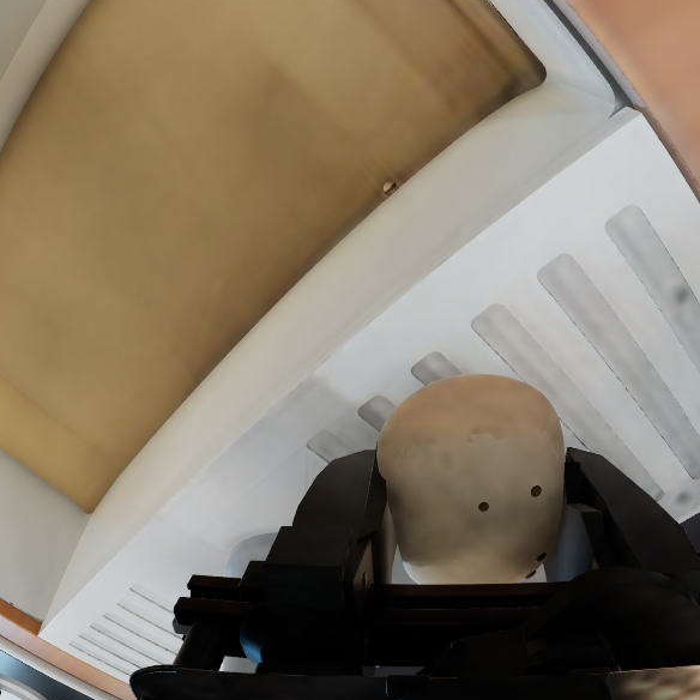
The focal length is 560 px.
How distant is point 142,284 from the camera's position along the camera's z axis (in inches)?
10.08

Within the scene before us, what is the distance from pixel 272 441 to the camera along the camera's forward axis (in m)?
0.152

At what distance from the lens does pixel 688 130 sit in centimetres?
9.5

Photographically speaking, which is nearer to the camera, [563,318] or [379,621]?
[379,621]

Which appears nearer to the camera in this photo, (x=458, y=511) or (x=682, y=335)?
(x=458, y=511)

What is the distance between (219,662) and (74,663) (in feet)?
0.877

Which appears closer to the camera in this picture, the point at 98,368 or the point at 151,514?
the point at 151,514

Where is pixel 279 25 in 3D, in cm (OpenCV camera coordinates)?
(-3.0, -12.4, 19.2)

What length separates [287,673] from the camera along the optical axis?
2.76 inches

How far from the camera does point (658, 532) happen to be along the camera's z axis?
0.075 m

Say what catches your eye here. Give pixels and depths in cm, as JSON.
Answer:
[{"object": "beige potato", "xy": [472, 525], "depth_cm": 9.5}]

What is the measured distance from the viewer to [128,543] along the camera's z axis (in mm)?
187

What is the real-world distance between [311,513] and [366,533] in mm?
13

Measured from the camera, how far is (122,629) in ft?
0.745

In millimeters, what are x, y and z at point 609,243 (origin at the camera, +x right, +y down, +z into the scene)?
(55, -24, 112)

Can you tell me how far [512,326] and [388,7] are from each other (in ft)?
0.442

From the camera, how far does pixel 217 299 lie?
256 millimetres

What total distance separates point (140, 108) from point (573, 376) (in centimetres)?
19.7
